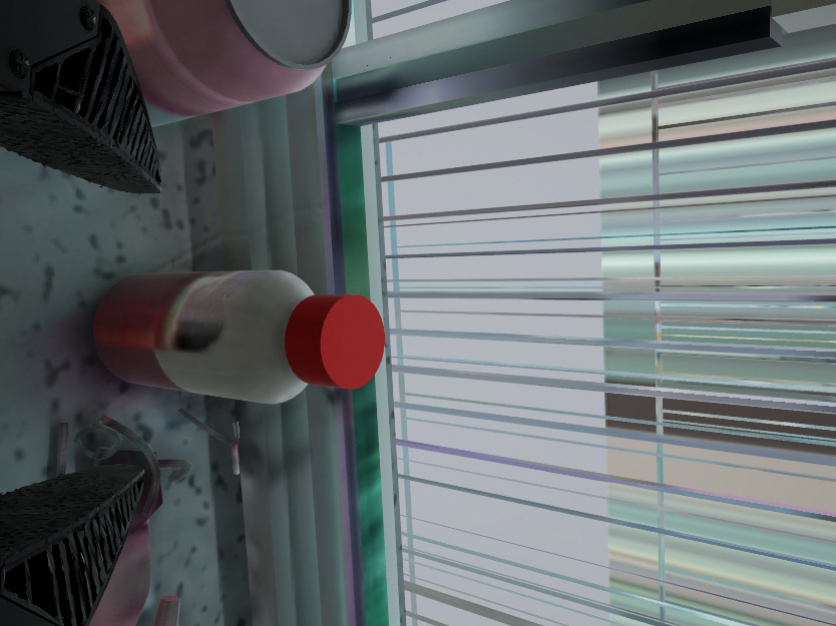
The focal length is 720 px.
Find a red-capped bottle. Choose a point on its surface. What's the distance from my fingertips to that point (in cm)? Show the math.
Where the fingertips would meet: at (150, 328), depth ≈ 19.8 cm
Red-capped bottle: at (142, 331), depth ≈ 26.4 cm
Ahead = object depth − fingertip depth = 26.4 − 19.8 = 6.6 cm
Right of the fingertips ≈ -2.6 cm
Down from the fingertips ≈ 0.2 cm
Distance = √(ahead² + right² + down²) = √(6.6² + (-2.6)² + 0.2²) = 7.1 cm
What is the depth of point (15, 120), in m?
0.13
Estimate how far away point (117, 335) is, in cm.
27.5
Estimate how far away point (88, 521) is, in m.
0.15
